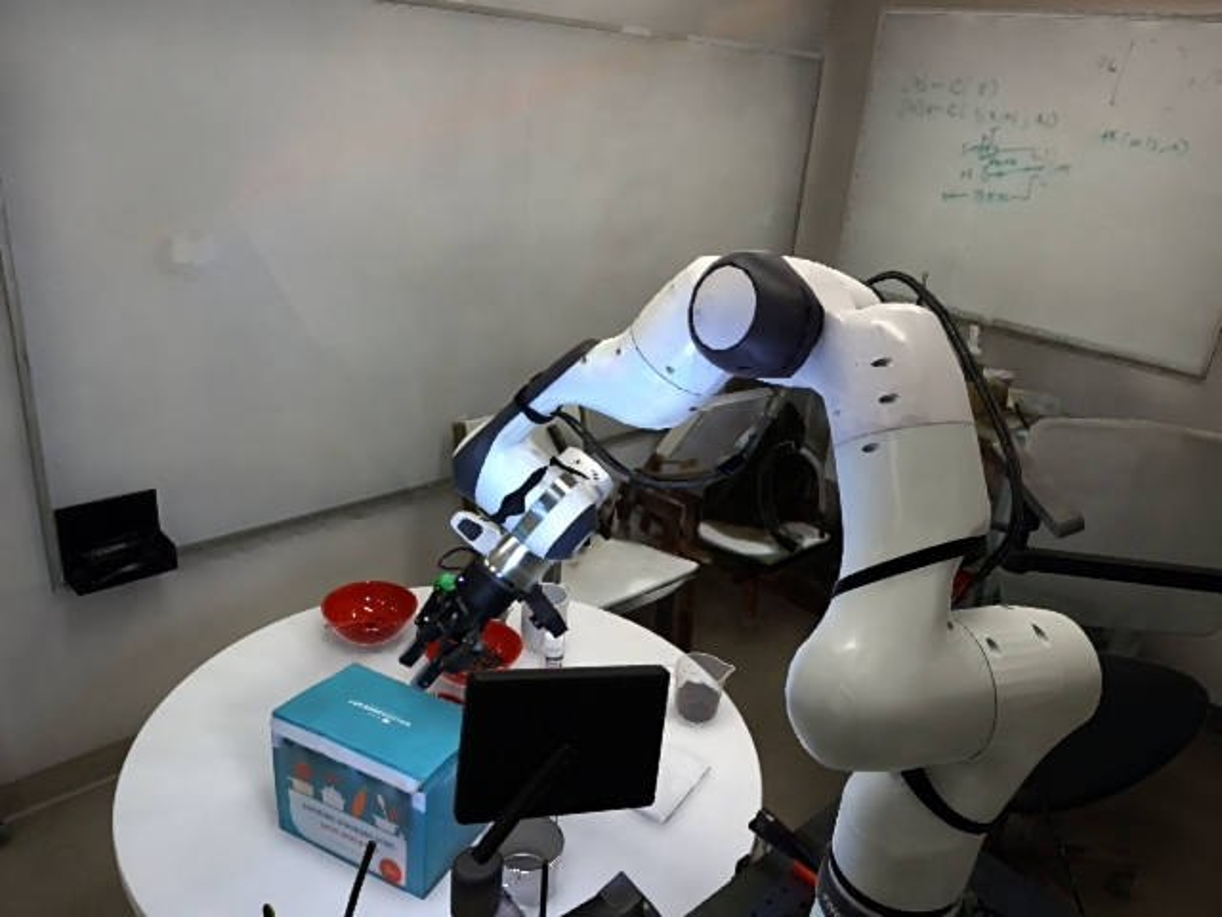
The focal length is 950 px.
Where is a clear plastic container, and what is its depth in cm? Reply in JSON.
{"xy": [695, 688], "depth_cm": 146.1}
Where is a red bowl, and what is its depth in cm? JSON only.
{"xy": [373, 604], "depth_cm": 170.6}
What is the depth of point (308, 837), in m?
1.21
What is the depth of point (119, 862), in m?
1.16
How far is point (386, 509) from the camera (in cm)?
260.3
